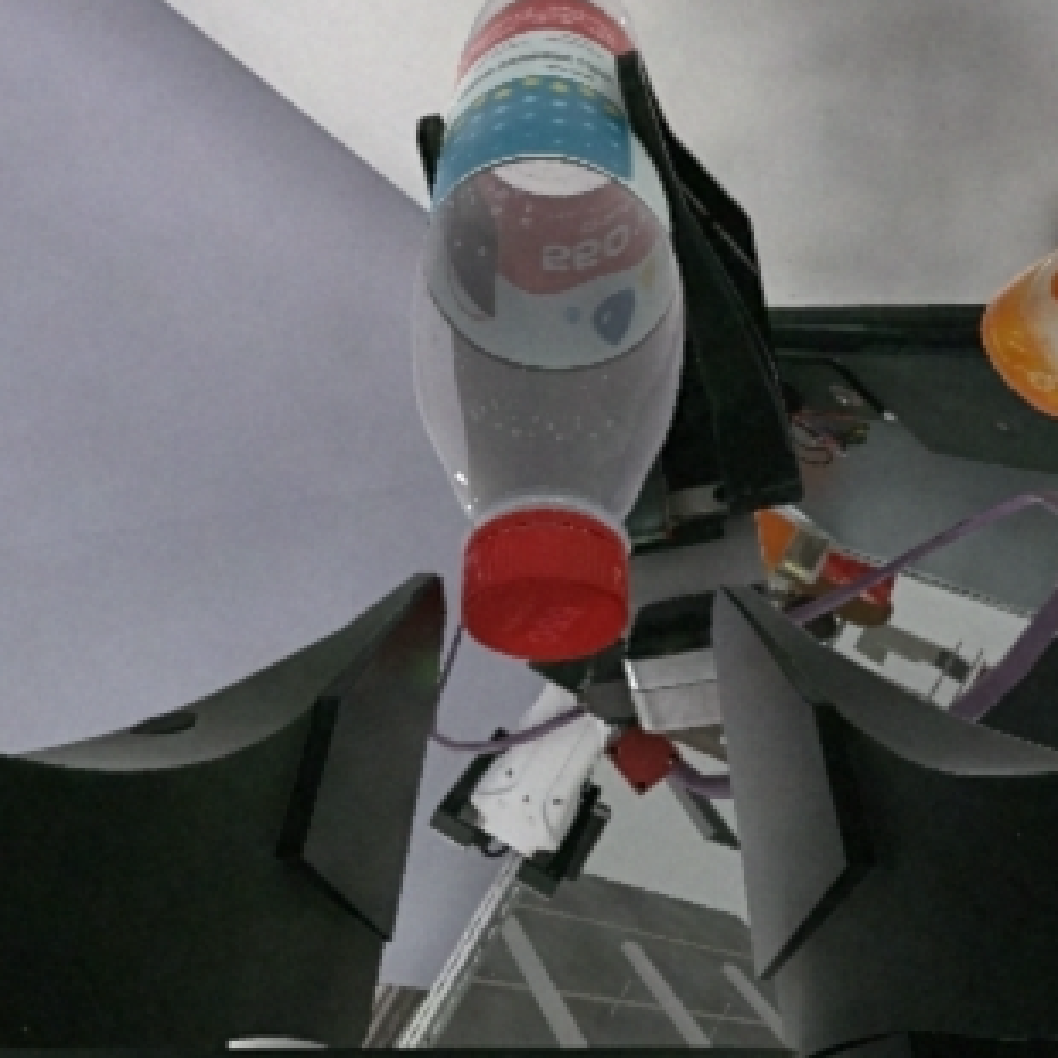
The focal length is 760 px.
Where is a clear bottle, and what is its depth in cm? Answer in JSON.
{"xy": [530, 411], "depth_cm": 14.3}
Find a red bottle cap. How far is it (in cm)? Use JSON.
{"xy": [554, 568], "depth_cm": 12.8}
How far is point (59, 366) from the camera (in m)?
0.630
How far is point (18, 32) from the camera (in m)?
0.567
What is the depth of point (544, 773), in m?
0.451
